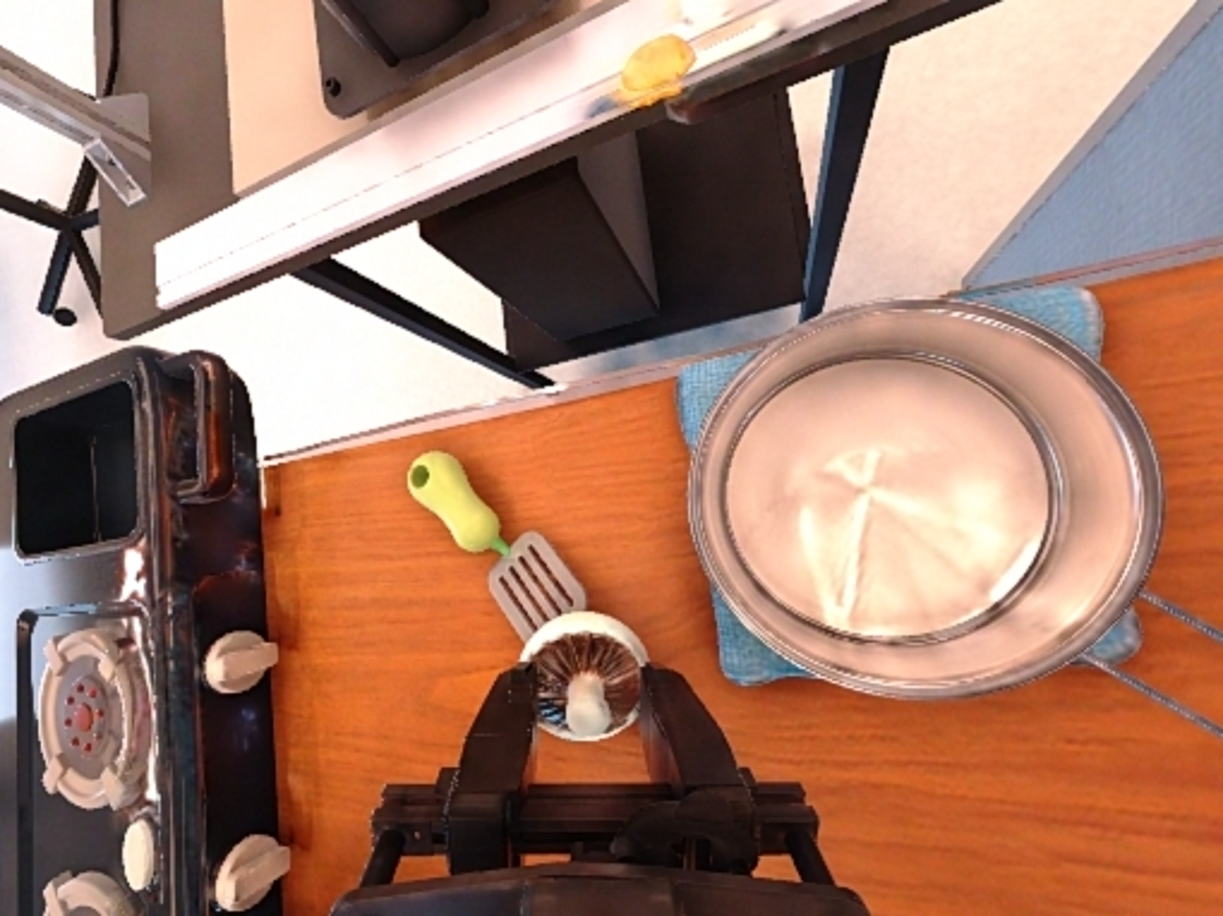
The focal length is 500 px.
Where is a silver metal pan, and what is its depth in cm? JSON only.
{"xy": [958, 447], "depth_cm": 13.8}
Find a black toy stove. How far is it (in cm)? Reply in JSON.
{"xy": [104, 559], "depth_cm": 23.2}
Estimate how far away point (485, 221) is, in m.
0.469
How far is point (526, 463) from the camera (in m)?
0.202
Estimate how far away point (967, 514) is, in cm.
13.7
